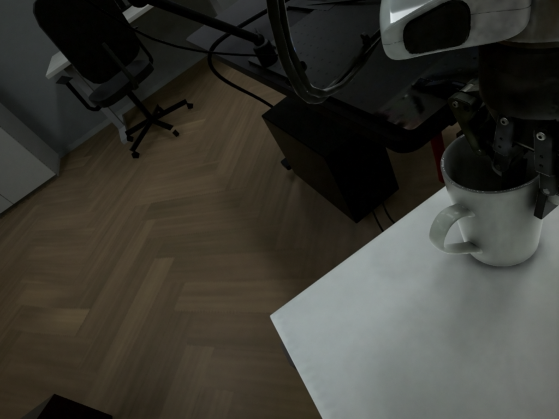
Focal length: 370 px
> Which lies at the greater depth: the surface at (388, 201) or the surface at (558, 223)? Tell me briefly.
The surface at (388, 201) is the more distant one.
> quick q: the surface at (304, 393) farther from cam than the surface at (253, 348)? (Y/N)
N
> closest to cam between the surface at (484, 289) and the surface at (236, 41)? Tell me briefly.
I'd say the surface at (484, 289).
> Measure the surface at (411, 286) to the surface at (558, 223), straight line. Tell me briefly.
~16.3 centimetres
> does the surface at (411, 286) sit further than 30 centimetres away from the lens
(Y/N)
Y
